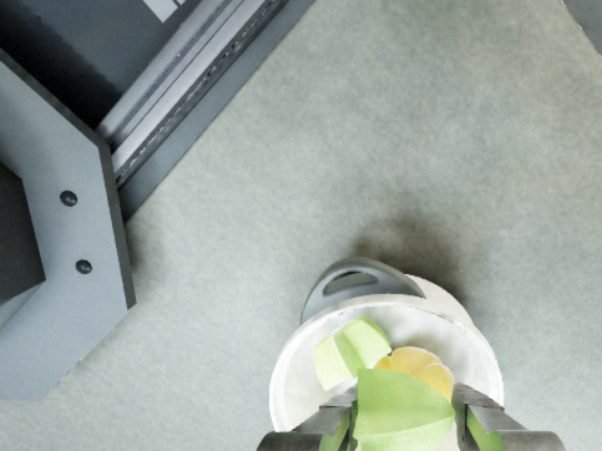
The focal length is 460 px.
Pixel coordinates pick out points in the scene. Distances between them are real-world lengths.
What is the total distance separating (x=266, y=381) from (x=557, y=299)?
0.19 metres

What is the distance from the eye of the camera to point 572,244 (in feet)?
0.79

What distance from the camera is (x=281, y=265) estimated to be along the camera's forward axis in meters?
0.28

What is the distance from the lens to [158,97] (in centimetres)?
24.8

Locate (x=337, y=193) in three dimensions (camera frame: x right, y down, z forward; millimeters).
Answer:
(22, -17, 257)

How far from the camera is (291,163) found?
0.845 feet

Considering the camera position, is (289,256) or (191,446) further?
(191,446)

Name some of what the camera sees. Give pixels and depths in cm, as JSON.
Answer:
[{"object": "green star shaped toy", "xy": [330, 359], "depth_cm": 25.5}]

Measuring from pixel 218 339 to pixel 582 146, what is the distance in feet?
0.79

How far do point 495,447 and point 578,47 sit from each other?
0.640 ft

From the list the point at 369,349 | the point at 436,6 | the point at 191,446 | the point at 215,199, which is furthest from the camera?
the point at 191,446

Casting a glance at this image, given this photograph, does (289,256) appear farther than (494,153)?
Yes

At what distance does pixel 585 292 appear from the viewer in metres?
0.24

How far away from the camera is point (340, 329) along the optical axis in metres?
0.26

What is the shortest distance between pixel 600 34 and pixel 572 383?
0.674ft

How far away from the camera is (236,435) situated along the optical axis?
31.5 centimetres

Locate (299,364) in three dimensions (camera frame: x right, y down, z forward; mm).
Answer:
(1, 83, 274)

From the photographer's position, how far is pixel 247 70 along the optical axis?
0.25 meters
